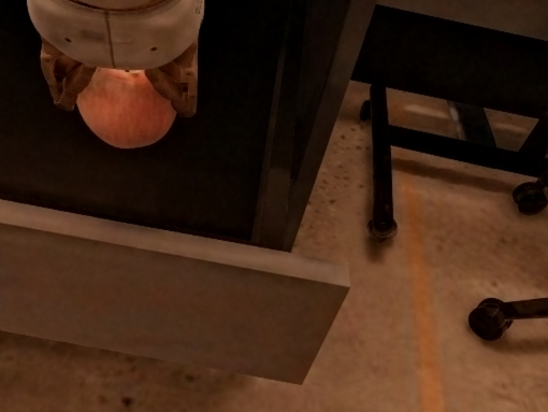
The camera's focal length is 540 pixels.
Operator: Tell me if the spot at pixel [256, 12] is nearer to the camera than 1.6 meters. Yes or no?
Robot: Yes.
Operator: Depth estimate for the office chair at [492, 329], please.
Robot: 0.893 meters.
Operator: Along the viewing direction, how far away is the spot at pixel [413, 29]?
Robot: 1.186 meters.
Operator: how far is it the spot at pixel [479, 101] to the spot at pixel [121, 287]
Robot: 1.154 meters.
